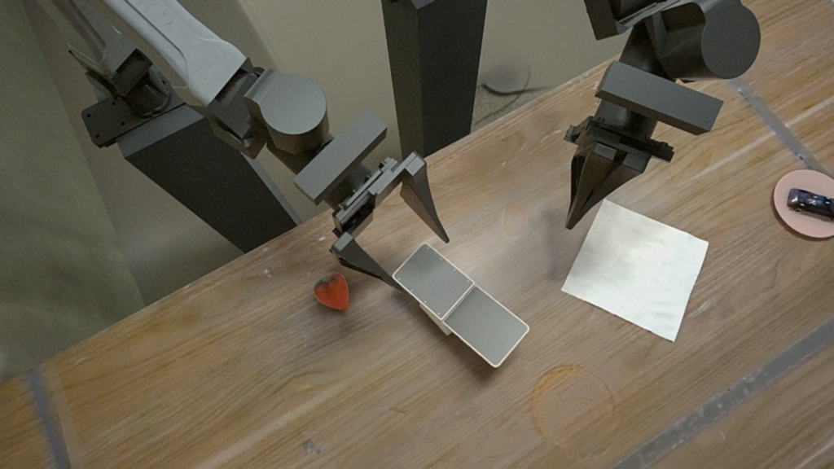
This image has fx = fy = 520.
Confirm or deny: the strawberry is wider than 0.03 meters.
yes

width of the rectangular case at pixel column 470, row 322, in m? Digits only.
0.062

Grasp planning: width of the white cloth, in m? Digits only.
0.148

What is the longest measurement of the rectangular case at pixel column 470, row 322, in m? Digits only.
0.165

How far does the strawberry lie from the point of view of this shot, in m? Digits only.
0.640

